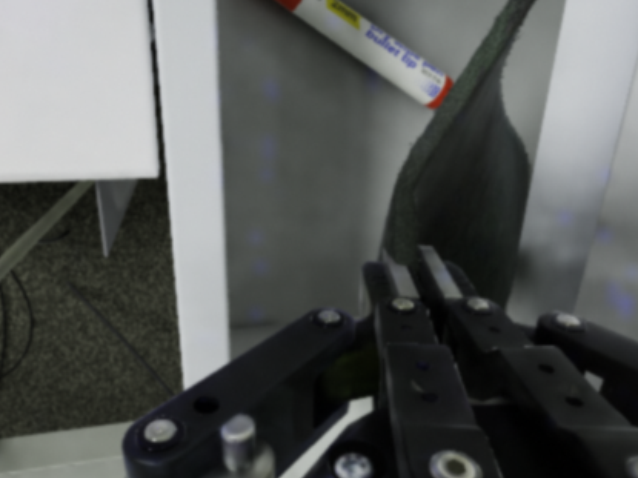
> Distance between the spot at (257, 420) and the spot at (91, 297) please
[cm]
Approximately 104.6 cm.
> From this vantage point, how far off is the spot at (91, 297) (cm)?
Approximately 102.9 cm.
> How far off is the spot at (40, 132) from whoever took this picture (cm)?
Approximately 25.5 cm.
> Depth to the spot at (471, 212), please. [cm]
Approximately 21.3 cm.
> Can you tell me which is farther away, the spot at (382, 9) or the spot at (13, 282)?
The spot at (13, 282).
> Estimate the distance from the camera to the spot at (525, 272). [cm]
Approximately 25.9 cm.
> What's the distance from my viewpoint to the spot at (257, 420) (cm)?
Approximately 9.3 cm.
